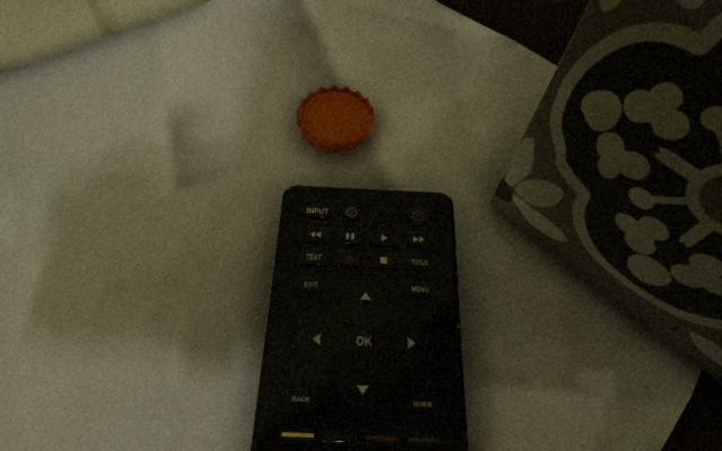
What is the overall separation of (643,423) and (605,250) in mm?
55

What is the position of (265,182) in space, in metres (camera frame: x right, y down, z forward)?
(-0.037, -0.017, 0.195)

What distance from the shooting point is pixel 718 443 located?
6.19 inches

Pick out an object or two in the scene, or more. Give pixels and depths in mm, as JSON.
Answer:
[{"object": "orange disc", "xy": [327, 118], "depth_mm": 207}]

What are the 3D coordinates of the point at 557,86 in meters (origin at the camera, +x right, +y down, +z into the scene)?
(0.055, -0.039, 0.140)

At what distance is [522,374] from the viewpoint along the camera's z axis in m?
0.163

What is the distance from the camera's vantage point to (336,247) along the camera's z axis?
0.151 meters

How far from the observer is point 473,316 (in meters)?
0.172

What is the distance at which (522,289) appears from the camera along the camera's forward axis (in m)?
0.178

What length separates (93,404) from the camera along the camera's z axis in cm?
15.3

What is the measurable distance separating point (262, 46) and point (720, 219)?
0.192m

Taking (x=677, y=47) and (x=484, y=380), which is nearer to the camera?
(x=677, y=47)

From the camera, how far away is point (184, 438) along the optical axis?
14.9 centimetres

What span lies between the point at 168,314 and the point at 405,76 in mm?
142

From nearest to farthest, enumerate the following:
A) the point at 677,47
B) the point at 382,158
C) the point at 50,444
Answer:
the point at 677,47 → the point at 50,444 → the point at 382,158

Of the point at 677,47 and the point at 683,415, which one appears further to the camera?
the point at 683,415

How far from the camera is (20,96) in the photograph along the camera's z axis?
0.212 metres
